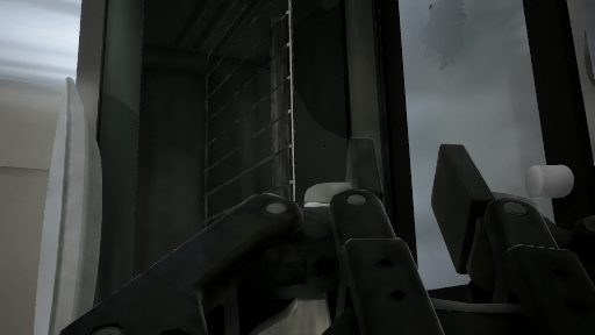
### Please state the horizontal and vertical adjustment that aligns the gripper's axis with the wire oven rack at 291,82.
left by 1.7 in; down by 1.3 in

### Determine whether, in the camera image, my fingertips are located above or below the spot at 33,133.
below

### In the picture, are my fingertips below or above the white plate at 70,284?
above

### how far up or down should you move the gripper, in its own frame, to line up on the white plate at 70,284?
down by 2.6 in

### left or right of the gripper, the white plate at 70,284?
left

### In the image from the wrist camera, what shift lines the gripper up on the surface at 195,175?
left by 5.8 in; down by 6.8 in

